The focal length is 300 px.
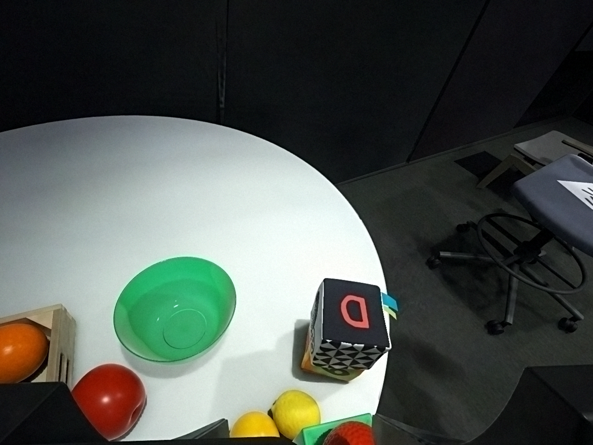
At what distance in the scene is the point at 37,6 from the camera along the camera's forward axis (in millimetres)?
744

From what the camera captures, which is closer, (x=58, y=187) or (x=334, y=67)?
(x=58, y=187)

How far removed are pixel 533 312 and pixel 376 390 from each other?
1.54 metres

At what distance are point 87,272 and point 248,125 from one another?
0.94 m

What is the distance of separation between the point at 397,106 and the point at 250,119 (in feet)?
3.20

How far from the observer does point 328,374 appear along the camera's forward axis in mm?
425

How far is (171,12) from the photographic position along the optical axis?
0.89m

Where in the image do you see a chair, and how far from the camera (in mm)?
(540, 193), 1207 mm

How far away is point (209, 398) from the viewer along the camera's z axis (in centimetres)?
39.5

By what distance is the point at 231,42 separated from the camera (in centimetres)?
100.7

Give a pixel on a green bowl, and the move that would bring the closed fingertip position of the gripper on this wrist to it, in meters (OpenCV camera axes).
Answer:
(190, 311), offset (-0.171, 0.046, 0.330)

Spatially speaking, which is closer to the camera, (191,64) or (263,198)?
(263,198)

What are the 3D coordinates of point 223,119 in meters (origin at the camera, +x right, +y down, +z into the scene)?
(-0.309, -0.431, 1.242)

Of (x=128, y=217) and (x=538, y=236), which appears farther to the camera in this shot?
(x=538, y=236)

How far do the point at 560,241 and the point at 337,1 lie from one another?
5.127ft

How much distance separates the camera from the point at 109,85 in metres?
0.94

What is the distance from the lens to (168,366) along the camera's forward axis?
41.4cm

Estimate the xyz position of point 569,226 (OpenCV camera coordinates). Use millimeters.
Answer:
(1002, 16, 1086)

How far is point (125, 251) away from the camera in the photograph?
20.98 inches
